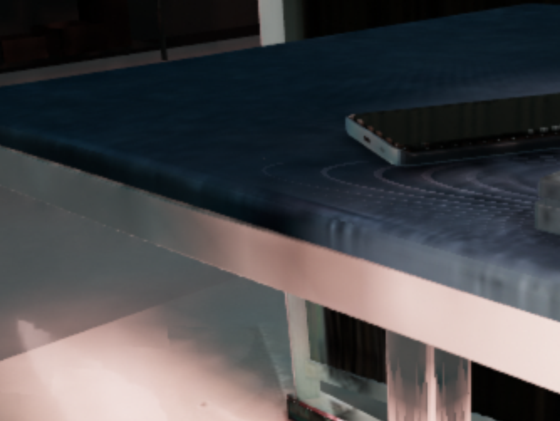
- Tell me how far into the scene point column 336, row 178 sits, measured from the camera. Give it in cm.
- 36.1 centimetres
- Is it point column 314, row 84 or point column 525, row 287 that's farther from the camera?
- Point column 314, row 84
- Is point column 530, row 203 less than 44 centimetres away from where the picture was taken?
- Yes
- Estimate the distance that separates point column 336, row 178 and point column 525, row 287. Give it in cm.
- 11.6 centimetres
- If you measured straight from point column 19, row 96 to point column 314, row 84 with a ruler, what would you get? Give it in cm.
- 17.4 centimetres
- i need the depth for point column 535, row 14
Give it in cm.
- 84.8 centimetres
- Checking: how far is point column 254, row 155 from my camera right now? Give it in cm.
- 40.4 centimetres
